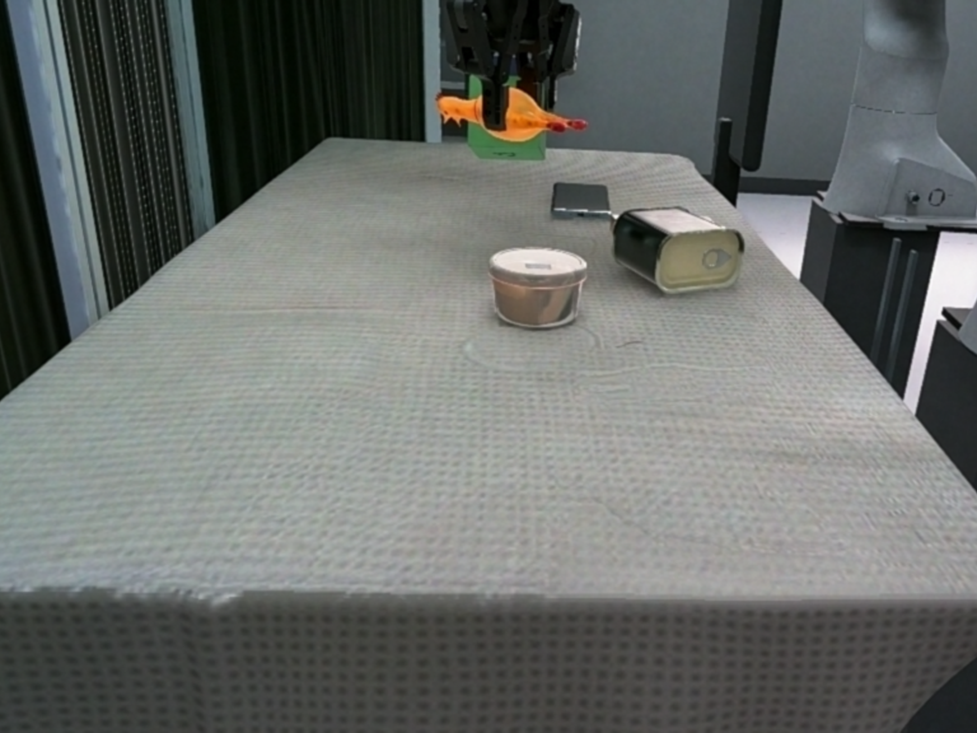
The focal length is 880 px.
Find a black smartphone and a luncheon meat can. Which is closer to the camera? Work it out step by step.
Black smartphone: at (574, 200), depth ≈ 112.2 cm
Luncheon meat can: at (655, 250), depth ≈ 81.4 cm
Compare the depths: 81.4 < 112.2
Closer: luncheon meat can
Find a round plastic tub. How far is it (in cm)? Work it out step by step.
Pixel: (562, 300)
Edges: (495, 308), (578, 304)
Size in pixels = √((578 − 495)² + (308 − 304)²) = 83 px
Real size ≈ 7.0 cm
Distance = focal length × real size ÷ size in pixels = 880 × 7.0 ÷ 83 = 74.2 cm
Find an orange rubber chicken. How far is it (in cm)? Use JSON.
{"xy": [519, 126], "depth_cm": 72.3}
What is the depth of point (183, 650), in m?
0.41
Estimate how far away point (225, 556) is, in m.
0.43
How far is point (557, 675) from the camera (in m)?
0.43
